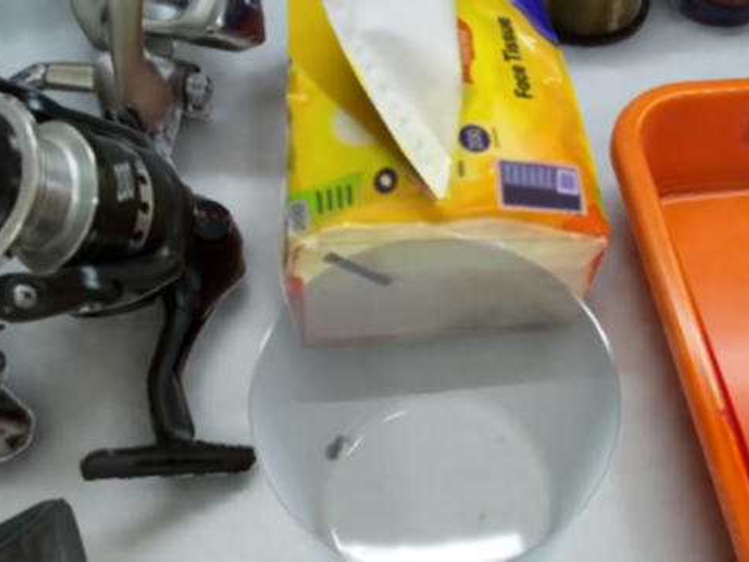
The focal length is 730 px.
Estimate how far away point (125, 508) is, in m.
0.236
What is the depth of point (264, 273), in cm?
28.9
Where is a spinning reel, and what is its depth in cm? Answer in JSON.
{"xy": [97, 183], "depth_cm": 21.6}
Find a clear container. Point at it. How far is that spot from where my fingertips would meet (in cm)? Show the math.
Where the fingertips would meet: pixel (427, 539), depth ≈ 9.8 cm
Clear container: pixel (394, 448), depth ≈ 24.6 cm
Forward = object depth − fingertip depth = 24.6 − 9.8 = 14.8 cm
Right of the fingertips ≈ -1.7 cm
Down from the fingertips ≈ 2.2 cm
Distance = √(forward² + right² + down²) = √(14.8² + (-1.7)² + 2.2²) = 15.1 cm
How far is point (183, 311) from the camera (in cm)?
25.2
